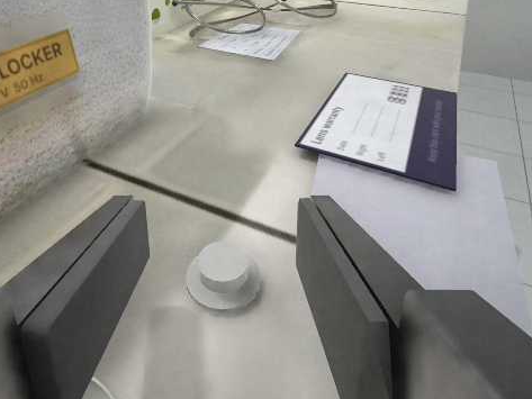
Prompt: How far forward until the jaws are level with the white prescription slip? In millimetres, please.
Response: 188

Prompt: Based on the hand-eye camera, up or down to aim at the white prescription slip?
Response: up

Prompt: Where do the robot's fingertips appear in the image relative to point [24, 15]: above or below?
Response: below

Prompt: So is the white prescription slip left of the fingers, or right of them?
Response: right

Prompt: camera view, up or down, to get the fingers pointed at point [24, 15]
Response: up

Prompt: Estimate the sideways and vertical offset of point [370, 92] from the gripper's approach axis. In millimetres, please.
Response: right by 71, up by 26

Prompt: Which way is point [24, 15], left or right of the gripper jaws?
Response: left

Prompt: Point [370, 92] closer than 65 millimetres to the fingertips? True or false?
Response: false

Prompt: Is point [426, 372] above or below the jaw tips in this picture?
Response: below

